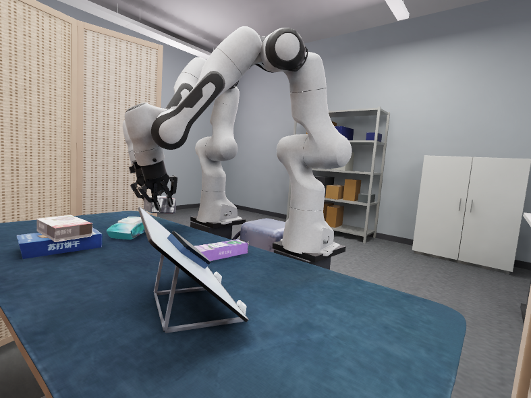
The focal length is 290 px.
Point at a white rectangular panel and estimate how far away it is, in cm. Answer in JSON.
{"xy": [156, 240], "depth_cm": 46.4}
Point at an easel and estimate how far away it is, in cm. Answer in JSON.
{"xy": [216, 322], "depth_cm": 53.7}
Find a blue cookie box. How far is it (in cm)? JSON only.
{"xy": [39, 248], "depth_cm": 82.2}
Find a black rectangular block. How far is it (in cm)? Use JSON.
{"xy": [188, 249], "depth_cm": 56.2}
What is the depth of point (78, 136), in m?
1.670
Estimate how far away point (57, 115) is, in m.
1.564
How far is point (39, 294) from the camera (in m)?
0.612
